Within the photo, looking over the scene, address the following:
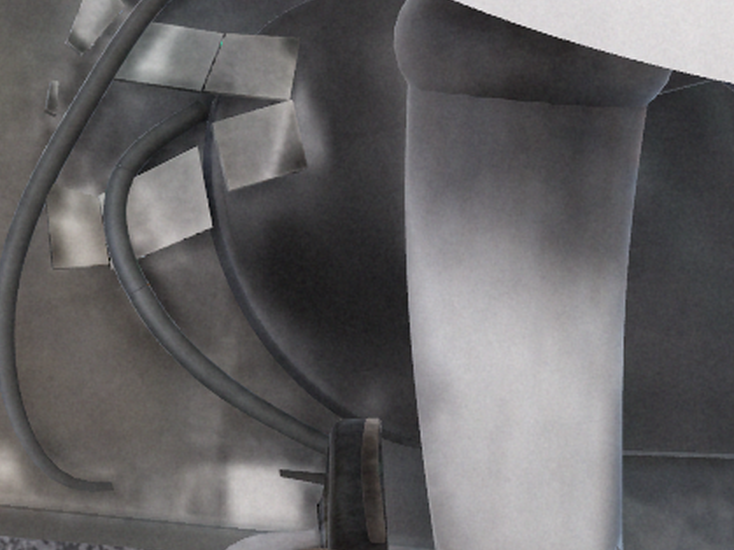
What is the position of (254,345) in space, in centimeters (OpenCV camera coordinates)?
(-2.2, 1.4, 24.1)

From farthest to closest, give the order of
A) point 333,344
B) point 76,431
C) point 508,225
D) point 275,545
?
point 333,344 > point 76,431 > point 508,225 > point 275,545

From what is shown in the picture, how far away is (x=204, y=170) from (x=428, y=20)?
0.242 ft

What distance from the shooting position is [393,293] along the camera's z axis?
0.256 meters

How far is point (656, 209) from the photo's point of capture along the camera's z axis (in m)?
0.306

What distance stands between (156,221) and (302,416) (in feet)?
0.155

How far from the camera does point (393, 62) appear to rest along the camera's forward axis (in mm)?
279

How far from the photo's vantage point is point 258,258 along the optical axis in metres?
0.244

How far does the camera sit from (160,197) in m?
0.237

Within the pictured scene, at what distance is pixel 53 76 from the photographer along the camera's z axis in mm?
241

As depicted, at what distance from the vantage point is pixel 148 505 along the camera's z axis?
8.58 inches

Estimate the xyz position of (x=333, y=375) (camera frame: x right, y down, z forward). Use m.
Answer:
(-0.007, 0.020, 0.242)

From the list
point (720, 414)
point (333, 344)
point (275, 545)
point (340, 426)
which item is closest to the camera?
point (275, 545)

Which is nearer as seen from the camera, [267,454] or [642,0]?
[642,0]

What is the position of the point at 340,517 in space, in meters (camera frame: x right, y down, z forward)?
(-0.003, 0.027, 0.135)

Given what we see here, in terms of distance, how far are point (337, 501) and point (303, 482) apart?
98 millimetres

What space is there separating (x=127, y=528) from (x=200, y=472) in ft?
0.054

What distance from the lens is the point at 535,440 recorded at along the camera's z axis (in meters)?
0.198

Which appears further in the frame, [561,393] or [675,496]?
[675,496]

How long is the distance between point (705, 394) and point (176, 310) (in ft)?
0.426

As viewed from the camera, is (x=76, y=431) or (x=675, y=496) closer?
(x=76, y=431)

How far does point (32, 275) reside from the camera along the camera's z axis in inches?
8.80

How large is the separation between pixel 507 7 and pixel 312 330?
0.369 ft
